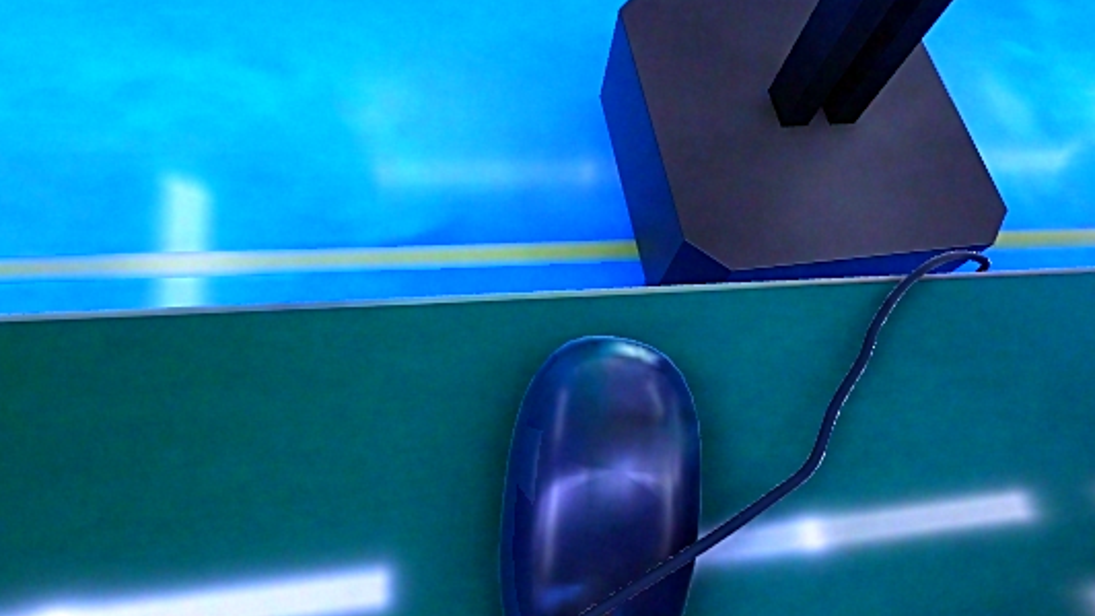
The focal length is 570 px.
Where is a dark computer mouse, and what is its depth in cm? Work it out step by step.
Location: (632, 495)
Edges: (502, 496), (701, 496)
Span in pixels = 701 - 502 = 199 px
Real span ≈ 6.3 cm
Distance = focal length * real span / span in pixels = 570 * 6.3 / 199 = 18.0 cm
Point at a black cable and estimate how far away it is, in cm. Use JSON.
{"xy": [748, 518], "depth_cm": 17.7}
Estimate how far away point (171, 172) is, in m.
1.049
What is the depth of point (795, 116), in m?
0.970
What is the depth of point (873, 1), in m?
0.775
